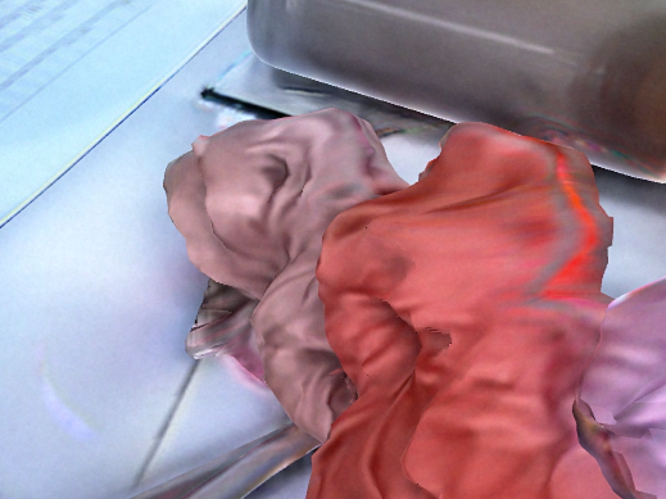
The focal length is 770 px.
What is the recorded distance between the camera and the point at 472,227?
0.608 feet

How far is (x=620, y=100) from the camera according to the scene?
0.887ft

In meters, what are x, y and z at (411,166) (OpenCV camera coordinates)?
(0.031, -0.033, 0.309)

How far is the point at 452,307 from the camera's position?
173mm

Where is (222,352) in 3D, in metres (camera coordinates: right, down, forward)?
(-0.036, 0.033, 0.252)

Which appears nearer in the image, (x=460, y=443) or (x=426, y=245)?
(x=460, y=443)

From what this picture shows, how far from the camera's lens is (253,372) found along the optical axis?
249 mm

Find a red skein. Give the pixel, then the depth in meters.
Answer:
[408, 302], 0.175 meters

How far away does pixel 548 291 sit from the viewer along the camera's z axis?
17.8 centimetres

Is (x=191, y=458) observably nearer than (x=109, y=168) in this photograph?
Yes

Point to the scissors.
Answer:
[186, 493]

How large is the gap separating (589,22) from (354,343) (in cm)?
15.0

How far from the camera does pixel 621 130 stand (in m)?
0.28

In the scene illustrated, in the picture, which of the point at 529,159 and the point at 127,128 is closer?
the point at 529,159

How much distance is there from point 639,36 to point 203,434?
195mm

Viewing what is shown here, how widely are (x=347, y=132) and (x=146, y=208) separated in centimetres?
8.7

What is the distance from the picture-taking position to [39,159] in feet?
0.90

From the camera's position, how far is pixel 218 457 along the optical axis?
0.23 meters

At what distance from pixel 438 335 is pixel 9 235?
16.6 cm
